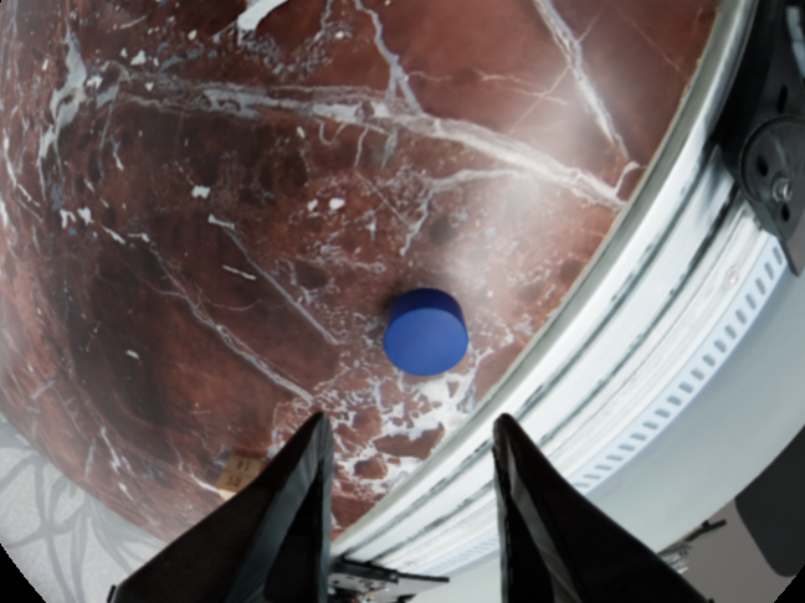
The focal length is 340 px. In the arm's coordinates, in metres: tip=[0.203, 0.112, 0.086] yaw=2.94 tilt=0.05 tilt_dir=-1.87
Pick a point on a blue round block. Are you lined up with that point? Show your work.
Blue round block: pixel (418, 336)
Going straight down, the gripper lands at: (413, 370)
Gap right in the image ≈ 0.002 m
Gap up in the image ≈ 0.015 m
Image right, in the arm's axes = (cos(yaw), sin(yaw)) = (cos(2.94), sin(2.94)) = (-0.980, 0.200)
Image up, in the arm's axes = (-sin(yaw), cos(yaw)) = (-0.200, -0.980)
Move = gap right × image right + gap up × image up = 0.002 × (-0.980, 0.200) + 0.015 × (-0.200, -0.980) = (-0.005, -0.014) m
Goal = tip + move = (0.203, 0.112) + (-0.005, -0.014) = (0.198, 0.098) m
Distance to move = √((-0.005)² + (-0.014)²) = 0.015 m
Lined up (within 0.02 m)? 0.015 < 0.02, so yes
